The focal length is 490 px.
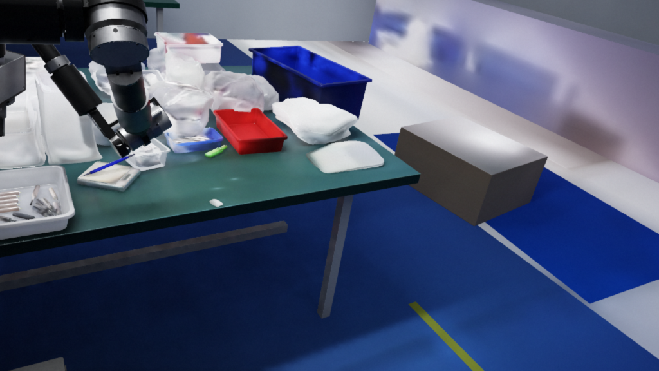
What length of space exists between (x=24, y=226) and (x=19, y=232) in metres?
0.021

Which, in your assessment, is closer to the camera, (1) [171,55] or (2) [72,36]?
(2) [72,36]

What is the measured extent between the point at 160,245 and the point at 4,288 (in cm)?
54.3

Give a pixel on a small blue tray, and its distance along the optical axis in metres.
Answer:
[208, 135], 1.624 metres

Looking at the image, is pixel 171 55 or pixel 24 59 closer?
pixel 24 59

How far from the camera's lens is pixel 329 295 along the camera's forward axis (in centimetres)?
198.7

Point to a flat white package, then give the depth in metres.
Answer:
(343,156), 1.651 metres

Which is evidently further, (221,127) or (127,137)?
(221,127)

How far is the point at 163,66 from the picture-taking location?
182.7 cm

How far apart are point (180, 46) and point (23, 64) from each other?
764 millimetres

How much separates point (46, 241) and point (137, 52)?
0.580 meters

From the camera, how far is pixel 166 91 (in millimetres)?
1541

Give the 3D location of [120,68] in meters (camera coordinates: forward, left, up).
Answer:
(0.787, 0.333, 0.186)

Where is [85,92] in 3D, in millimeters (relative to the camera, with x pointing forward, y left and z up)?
(1028, 507, 193)

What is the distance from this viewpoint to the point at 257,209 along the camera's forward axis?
1.363 m

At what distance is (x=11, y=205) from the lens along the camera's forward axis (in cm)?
115.4

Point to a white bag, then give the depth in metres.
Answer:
[323,122], 1.725 metres

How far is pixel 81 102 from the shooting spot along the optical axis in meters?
1.024

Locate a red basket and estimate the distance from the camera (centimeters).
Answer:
[243, 127], 176.7 centimeters

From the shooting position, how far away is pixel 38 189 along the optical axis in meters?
1.226

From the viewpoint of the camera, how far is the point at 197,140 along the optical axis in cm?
158.2
